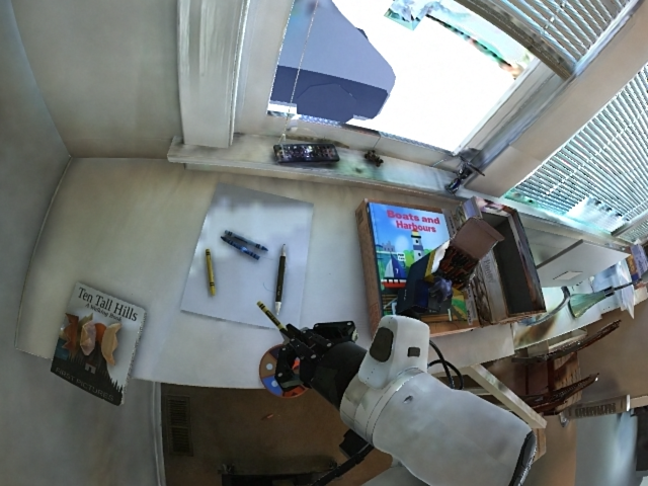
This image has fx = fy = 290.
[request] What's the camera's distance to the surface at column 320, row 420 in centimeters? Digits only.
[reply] 136.5
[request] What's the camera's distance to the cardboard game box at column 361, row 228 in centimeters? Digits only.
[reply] 60.8
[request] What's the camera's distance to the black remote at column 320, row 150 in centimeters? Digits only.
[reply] 57.7
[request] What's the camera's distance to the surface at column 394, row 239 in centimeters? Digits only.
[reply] 56.9
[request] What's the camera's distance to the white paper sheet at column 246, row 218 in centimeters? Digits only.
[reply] 56.5
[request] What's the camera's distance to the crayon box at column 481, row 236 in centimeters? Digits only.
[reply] 42.7
